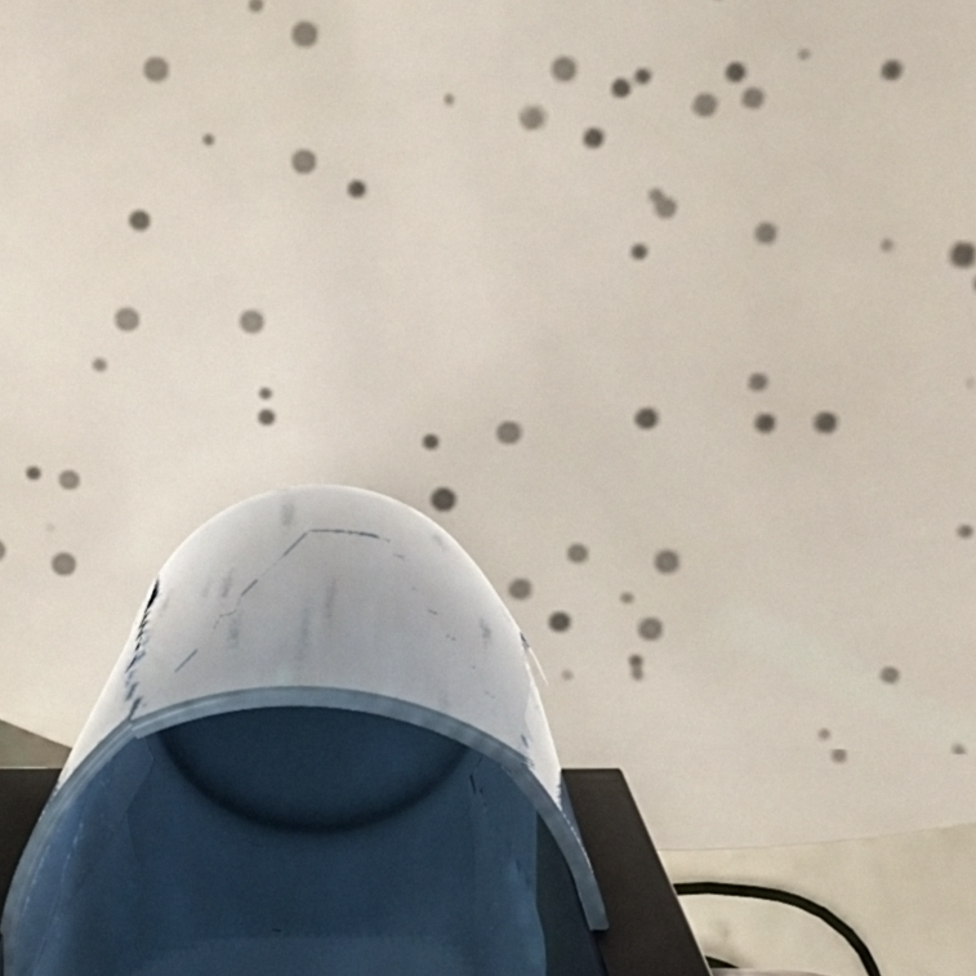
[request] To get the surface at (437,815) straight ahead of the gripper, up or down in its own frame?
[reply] down
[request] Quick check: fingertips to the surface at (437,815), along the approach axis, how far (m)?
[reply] 0.033
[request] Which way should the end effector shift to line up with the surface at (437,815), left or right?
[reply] right
